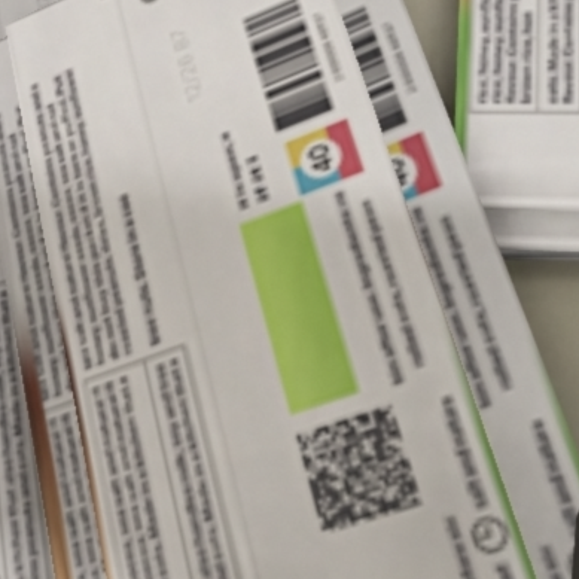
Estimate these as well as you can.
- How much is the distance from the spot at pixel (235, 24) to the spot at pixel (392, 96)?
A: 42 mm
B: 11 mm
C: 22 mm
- A
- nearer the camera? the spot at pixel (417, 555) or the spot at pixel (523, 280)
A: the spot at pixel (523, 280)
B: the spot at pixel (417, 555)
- B
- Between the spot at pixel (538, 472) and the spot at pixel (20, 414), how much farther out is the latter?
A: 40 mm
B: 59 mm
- A
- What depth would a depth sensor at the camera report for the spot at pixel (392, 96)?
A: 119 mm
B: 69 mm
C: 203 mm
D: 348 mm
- C
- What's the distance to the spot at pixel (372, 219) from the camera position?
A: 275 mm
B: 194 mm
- B
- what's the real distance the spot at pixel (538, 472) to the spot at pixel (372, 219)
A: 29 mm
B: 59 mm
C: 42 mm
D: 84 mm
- B
